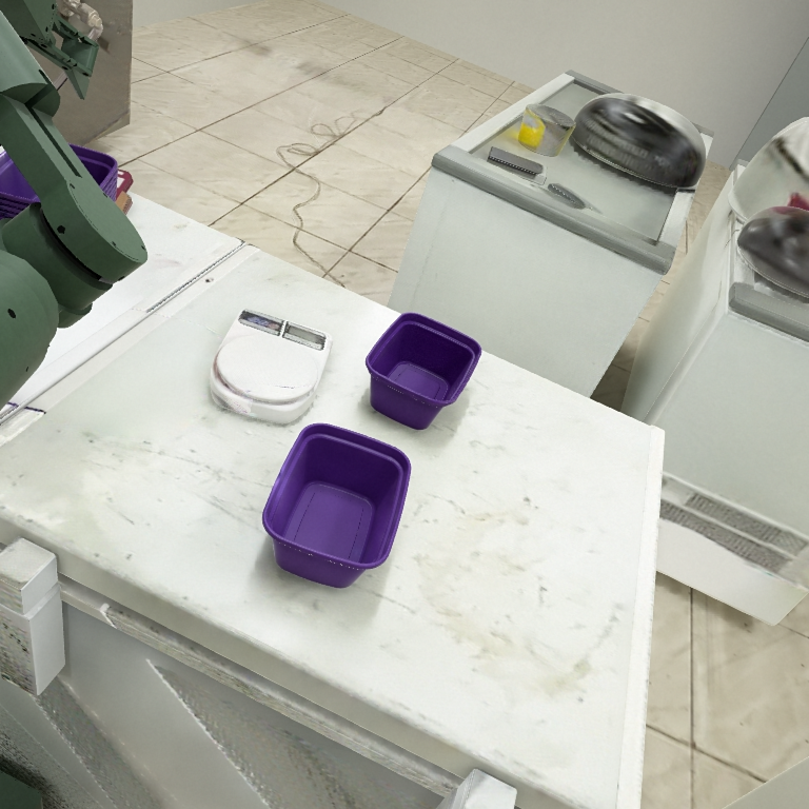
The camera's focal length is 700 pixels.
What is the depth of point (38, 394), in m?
0.763
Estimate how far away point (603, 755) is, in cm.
63.3
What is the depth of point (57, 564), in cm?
65.7
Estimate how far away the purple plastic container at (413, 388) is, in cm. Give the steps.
Real span ≈ 12.5 cm
Edge pixels: (371, 348), (461, 393)
Apparent span = sqrt((461 - 371)^2 + (393 - 348)^2) = 101 px
Depth = focal length * real span / apparent span = 700 * 12.5 / 101 = 86.6 cm
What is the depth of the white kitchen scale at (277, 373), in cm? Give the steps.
Real span ≈ 12.8 cm
Edge pixels: (216, 352), (319, 384)
Apparent span = sqrt((319 - 216)^2 + (384 - 352)^2) = 108 px
Depth = focal length * real span / apparent span = 700 * 12.8 / 108 = 83.0 cm
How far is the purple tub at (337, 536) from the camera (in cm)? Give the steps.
Real span ≈ 16.6 cm
Edge pixels: (310, 581), (359, 433)
Apparent span = sqrt((359 - 310)^2 + (581 - 433)^2) = 156 px
Depth = focal length * real span / apparent span = 700 * 16.6 / 156 = 74.5 cm
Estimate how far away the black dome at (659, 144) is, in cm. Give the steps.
Real span ≈ 38.0 cm
Edge pixels: (579, 110), (705, 164)
Apparent span = sqrt((705 - 579)^2 + (164 - 110)^2) = 137 px
Depth = focal length * real span / apparent span = 700 * 38.0 / 137 = 194.2 cm
